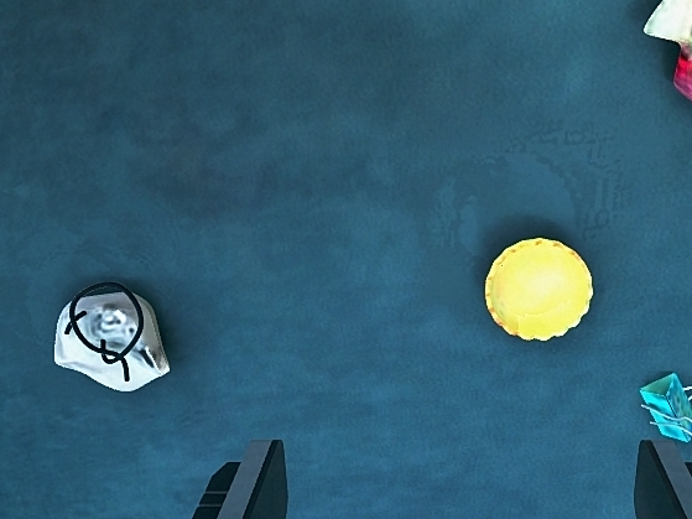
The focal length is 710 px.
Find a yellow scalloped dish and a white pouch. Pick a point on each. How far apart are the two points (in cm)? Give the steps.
Yellow scalloped dish: at (541, 302), depth ≈ 32.1 cm
White pouch: at (99, 326), depth ≈ 30.0 cm
Offset in the image plane ≈ 18.9 cm
Depth offset = 32.1 - 30.0 = 2.1 cm
Total distance = √(offset in the image plane² + depth offset²) = √(18.9² + 2.1²) = 19.0 cm
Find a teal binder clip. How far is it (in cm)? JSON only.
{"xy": [664, 396], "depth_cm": 32.7}
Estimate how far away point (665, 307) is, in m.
0.328
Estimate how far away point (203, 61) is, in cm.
28.9
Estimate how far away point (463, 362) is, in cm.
33.7
